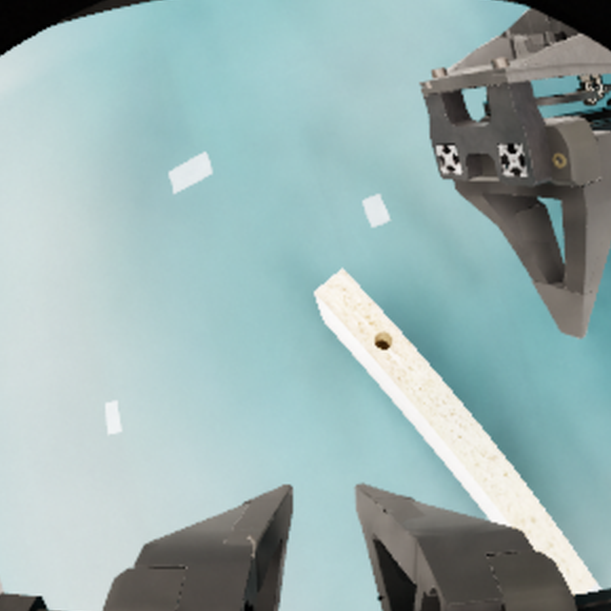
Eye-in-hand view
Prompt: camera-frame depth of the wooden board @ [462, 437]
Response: about 186 millimeters

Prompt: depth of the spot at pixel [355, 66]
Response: about 305 millimeters

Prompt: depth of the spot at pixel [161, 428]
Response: about 256 millimeters

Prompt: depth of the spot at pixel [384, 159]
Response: about 283 millimeters

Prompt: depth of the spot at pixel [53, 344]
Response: about 279 millimeters

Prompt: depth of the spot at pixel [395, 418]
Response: about 243 millimeters

